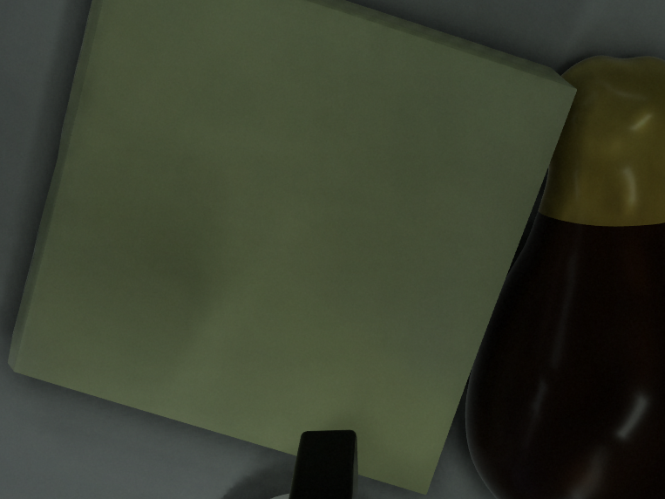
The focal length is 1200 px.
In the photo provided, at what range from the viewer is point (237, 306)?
21.0 centimetres

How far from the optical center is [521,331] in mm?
208

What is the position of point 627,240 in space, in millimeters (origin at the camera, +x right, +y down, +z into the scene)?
(50, -2, 203)

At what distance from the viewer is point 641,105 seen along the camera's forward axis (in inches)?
7.77

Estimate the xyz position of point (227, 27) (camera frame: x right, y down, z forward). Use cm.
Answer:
(-1.7, -3.6, 19.6)

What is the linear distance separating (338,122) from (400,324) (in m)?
0.037

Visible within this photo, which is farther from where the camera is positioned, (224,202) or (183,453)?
(183,453)

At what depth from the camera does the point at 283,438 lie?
21.6 cm

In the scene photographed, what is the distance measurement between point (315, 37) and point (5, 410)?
9.4 centimetres

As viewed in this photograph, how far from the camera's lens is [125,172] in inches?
8.02

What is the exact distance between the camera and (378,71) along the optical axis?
0.645 ft

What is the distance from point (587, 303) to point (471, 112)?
0.125 ft

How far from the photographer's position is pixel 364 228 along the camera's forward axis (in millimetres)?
205

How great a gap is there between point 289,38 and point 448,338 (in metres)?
0.058

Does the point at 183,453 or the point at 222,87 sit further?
the point at 183,453

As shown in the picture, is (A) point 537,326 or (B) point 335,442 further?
(A) point 537,326

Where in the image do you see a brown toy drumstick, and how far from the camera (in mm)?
(586,432), 201 mm

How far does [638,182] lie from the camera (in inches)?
7.97
